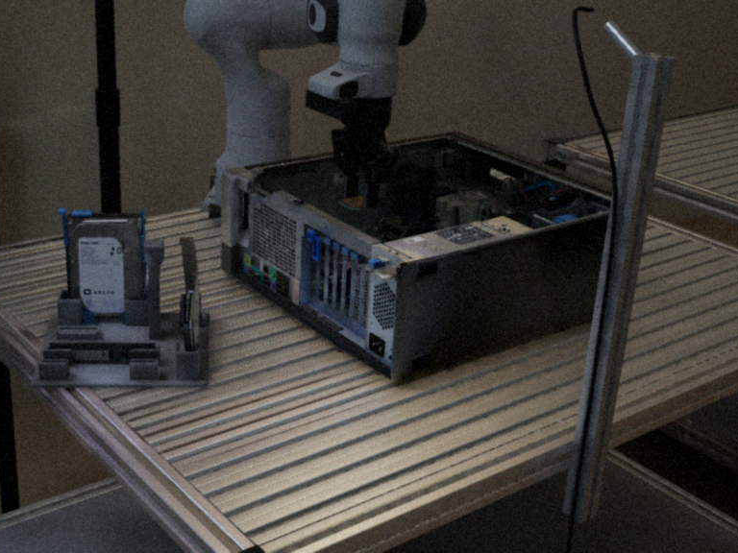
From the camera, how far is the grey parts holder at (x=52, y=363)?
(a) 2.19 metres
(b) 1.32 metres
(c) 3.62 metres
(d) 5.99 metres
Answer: (b) 1.32 metres
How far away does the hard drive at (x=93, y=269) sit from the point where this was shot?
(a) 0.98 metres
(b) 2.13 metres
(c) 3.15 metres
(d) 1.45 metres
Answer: (d) 1.45 metres
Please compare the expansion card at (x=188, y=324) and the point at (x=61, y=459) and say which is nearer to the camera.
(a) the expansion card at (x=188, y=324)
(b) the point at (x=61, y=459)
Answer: (a) the expansion card at (x=188, y=324)
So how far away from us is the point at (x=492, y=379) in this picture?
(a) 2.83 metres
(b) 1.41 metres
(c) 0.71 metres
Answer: (b) 1.41 metres
